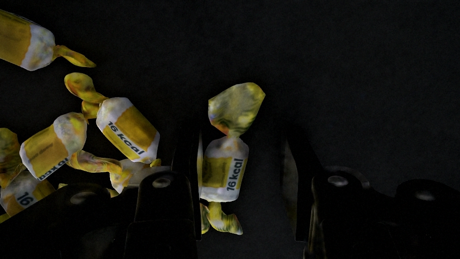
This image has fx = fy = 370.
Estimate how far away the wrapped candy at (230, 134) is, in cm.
13.8
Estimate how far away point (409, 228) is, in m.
0.08
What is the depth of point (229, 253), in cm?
16.2
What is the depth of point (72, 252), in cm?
8.2
